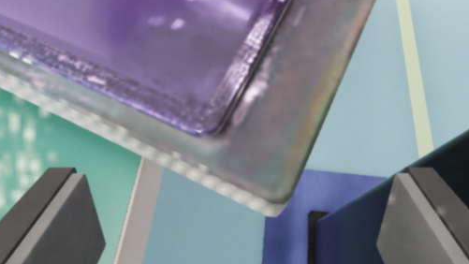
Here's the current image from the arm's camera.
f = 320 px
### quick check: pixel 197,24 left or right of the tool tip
left

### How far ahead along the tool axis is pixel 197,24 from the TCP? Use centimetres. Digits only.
5.9

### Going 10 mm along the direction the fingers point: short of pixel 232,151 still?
Yep.

